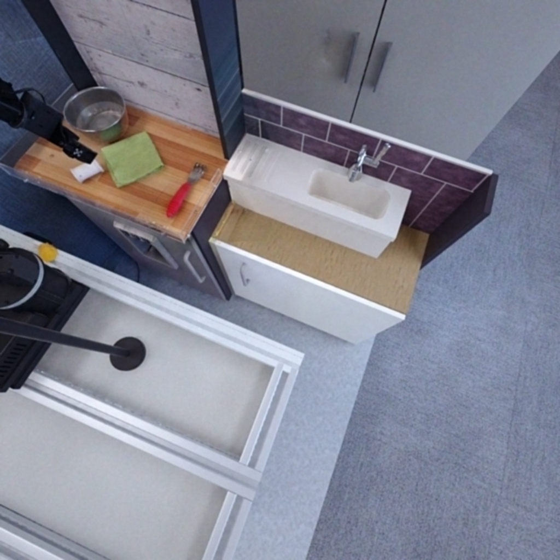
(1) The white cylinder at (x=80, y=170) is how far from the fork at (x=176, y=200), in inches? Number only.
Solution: 7.9
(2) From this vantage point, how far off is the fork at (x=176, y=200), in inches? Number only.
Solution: 23.4
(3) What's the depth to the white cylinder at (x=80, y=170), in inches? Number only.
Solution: 23.6
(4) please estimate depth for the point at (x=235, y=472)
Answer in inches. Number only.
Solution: 18.2
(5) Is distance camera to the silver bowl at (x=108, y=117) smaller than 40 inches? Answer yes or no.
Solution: yes
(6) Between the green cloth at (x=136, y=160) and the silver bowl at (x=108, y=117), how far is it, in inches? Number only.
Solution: 5.9
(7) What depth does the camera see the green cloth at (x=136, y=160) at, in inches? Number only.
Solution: 25.0
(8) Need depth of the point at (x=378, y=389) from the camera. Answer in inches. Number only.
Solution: 40.7
